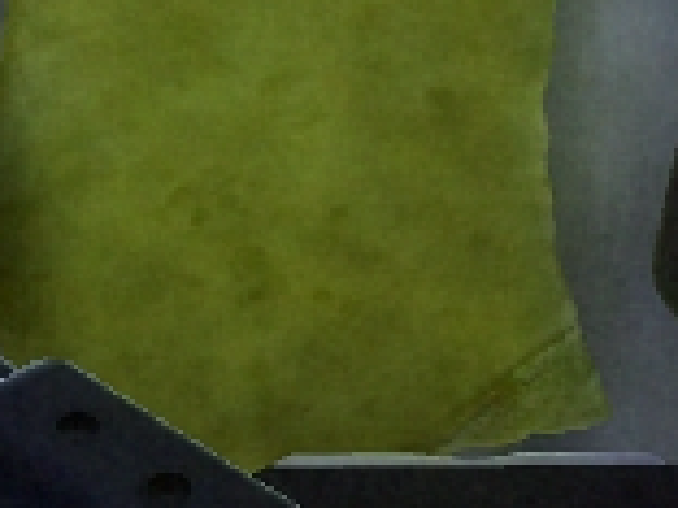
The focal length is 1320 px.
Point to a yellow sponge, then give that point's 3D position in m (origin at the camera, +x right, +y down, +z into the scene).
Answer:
[315, 267], at (-0.003, 0.001, 0.162)

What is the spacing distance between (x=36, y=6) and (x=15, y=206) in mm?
24

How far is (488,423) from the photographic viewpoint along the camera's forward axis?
169 mm

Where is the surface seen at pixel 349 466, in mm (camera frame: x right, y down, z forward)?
(0, 16, 103)

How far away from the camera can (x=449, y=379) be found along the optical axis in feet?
0.55

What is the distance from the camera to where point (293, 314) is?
0.532 ft

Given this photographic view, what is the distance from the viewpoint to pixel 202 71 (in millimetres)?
157

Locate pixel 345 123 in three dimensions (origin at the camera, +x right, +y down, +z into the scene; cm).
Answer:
(0.1, -1.6, 16.1)

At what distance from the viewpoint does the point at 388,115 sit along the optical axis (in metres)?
0.16

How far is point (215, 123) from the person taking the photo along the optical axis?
6.23 inches

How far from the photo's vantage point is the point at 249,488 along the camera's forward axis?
3.50 inches

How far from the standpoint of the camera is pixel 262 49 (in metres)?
0.16
